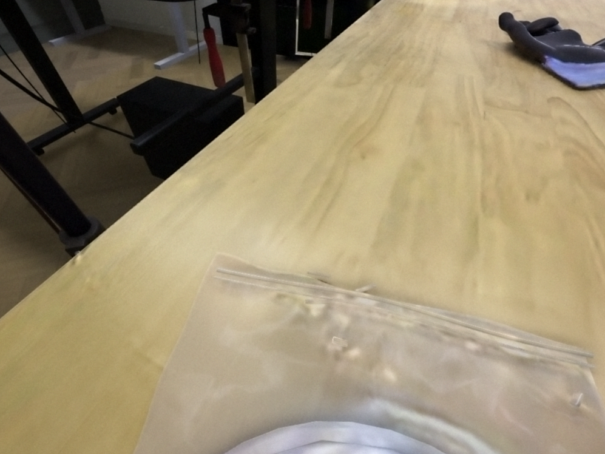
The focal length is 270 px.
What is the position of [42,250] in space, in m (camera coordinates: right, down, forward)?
(-0.955, 0.087, 0.897)

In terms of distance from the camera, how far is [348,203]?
169mm

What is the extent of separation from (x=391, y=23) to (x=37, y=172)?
19.95 inches

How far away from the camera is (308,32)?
6.274 ft

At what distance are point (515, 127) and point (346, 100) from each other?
13.9 centimetres

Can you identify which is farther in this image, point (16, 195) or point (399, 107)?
point (16, 195)

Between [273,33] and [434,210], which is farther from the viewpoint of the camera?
[273,33]

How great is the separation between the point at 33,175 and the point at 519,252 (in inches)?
11.30

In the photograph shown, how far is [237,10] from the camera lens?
1.459 feet

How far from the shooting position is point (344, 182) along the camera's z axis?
0.597 feet

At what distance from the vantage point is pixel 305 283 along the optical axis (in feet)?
0.407

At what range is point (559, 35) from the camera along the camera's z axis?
1.159ft

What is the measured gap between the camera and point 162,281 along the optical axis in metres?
0.126

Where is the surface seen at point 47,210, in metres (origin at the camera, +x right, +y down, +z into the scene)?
(-0.182, -0.011, 0.175)

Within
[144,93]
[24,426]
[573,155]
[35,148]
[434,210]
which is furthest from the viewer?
[35,148]

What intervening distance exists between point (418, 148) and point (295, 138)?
0.303ft

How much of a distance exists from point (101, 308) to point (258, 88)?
765 mm

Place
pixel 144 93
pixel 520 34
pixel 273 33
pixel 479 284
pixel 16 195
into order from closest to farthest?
pixel 479 284, pixel 520 34, pixel 273 33, pixel 144 93, pixel 16 195

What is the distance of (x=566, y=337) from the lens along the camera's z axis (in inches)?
4.87

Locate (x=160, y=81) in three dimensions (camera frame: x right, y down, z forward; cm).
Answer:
(-51.5, -52.0, 92.9)

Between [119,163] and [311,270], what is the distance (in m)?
1.470

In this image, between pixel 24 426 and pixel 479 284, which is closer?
pixel 24 426

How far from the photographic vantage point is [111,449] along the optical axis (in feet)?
0.276
